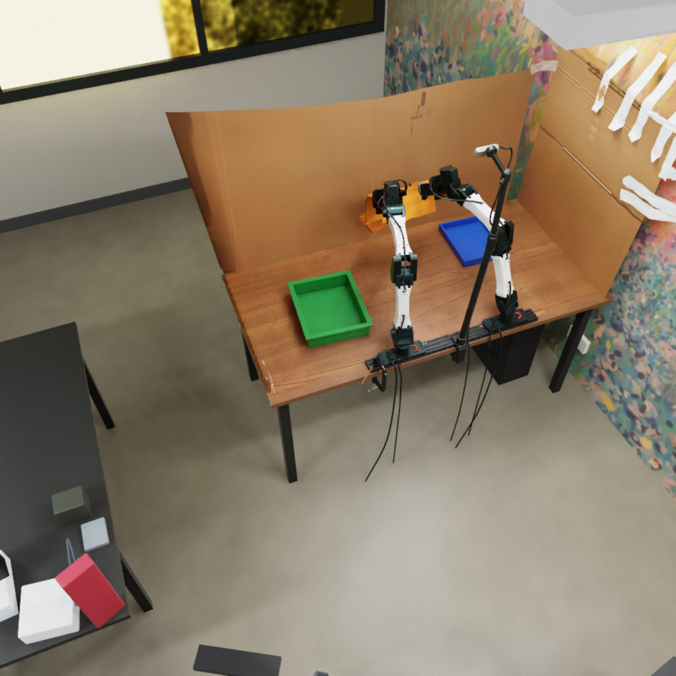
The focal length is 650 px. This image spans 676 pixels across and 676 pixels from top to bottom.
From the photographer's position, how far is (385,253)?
124.09 inches

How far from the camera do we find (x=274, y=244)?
10.001 feet

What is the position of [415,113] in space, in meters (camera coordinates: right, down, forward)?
(0.336, -0.971, 2.803)

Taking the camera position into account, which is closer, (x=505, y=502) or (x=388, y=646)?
(x=388, y=646)

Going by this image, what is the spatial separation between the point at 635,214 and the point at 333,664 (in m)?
2.203

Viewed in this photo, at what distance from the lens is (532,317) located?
9.312 feet

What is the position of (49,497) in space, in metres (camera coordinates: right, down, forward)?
(-1.030, 0.570, 2.313)

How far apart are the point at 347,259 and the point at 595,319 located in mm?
1284

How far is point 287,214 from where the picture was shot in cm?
296.2

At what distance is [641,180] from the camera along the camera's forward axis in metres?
2.564

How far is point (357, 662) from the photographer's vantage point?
8.600ft

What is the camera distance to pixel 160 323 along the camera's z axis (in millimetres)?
3873

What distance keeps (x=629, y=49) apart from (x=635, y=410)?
1638 millimetres

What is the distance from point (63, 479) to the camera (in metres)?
2.360

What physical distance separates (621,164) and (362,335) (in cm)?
127.4

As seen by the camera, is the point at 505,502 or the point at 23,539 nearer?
the point at 23,539

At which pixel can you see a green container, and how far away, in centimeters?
(321,304), 292.4 centimeters

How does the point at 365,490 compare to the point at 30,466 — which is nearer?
the point at 30,466
